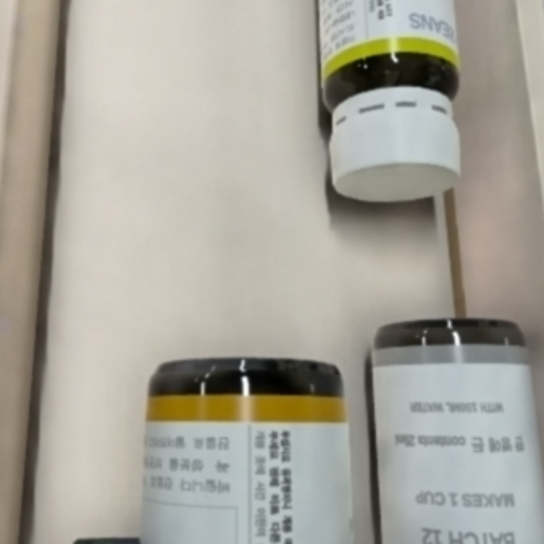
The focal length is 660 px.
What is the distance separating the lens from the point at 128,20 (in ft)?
0.396

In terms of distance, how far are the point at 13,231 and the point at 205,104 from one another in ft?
0.153

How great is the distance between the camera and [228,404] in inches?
2.75

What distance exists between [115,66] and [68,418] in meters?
0.063

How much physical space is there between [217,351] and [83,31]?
6.4cm

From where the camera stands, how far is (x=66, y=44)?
0.382 feet

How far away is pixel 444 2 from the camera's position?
0.111m

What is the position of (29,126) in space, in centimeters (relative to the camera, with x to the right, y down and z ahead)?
(-3.8, -2.3, 9.8)

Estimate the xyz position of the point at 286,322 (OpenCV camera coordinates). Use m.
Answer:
(0.002, 0.009, 0.118)

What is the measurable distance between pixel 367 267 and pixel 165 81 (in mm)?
51

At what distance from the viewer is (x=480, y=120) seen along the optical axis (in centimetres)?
12.2

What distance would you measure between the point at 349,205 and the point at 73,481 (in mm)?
68

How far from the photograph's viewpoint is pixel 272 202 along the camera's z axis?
122 millimetres

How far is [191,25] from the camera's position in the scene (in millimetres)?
124

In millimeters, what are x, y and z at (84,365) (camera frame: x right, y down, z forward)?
(-31, 15, 108)

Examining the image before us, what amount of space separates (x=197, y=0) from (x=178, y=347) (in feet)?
0.222

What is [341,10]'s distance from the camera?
112 mm

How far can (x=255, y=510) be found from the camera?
0.068 metres
